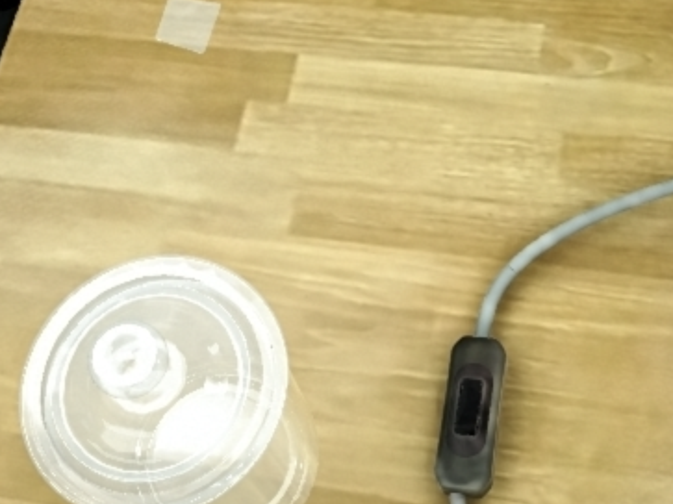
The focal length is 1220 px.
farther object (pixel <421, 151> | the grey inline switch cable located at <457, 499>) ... pixel <421, 151>
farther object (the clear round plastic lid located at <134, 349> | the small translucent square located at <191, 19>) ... the small translucent square
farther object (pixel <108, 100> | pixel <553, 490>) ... pixel <108, 100>
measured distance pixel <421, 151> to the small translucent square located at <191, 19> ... 13cm
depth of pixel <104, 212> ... 55cm
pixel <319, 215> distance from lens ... 53cm
